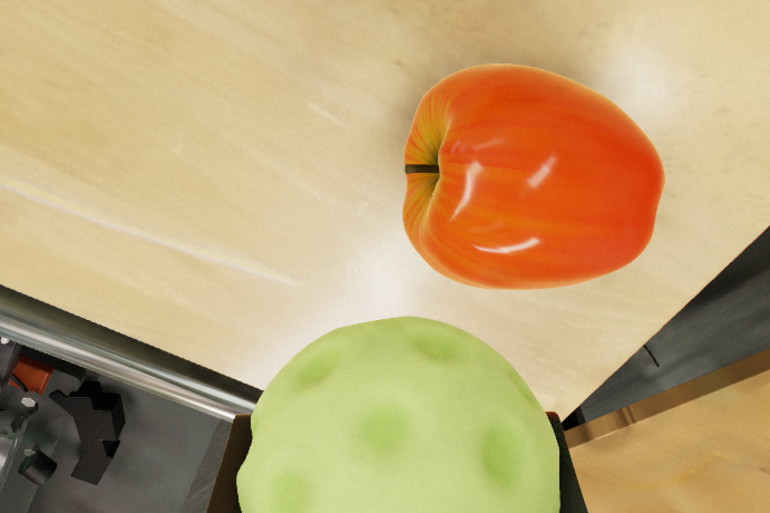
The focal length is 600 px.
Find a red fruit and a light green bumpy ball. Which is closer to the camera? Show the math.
Red fruit: at (485, 151), depth ≈ 17.0 cm
Light green bumpy ball: at (396, 429), depth ≈ 9.8 cm
Depths: 9.8 < 17.0
Closer: light green bumpy ball
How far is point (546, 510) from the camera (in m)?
0.101
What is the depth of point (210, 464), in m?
1.678
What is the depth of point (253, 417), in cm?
12.1
